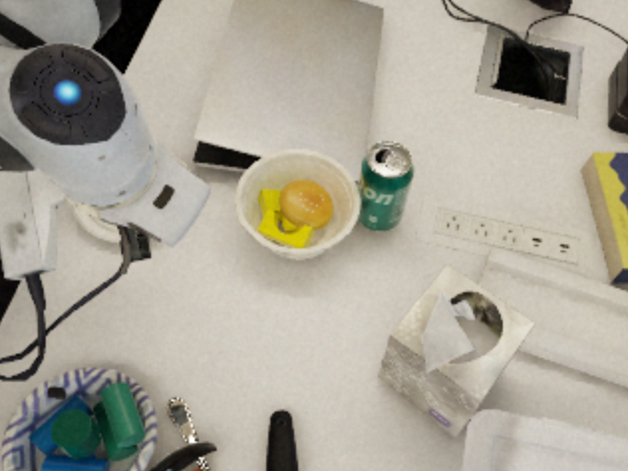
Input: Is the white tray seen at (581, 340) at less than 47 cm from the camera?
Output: nope
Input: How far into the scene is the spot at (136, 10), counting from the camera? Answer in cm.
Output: around 219.0 cm
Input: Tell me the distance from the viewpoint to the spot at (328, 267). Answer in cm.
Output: around 89.9 cm
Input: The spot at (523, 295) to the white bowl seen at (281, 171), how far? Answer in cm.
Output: around 34.8 cm
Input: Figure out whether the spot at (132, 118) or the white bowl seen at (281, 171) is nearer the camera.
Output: the spot at (132, 118)
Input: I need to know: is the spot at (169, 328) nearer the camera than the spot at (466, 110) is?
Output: yep
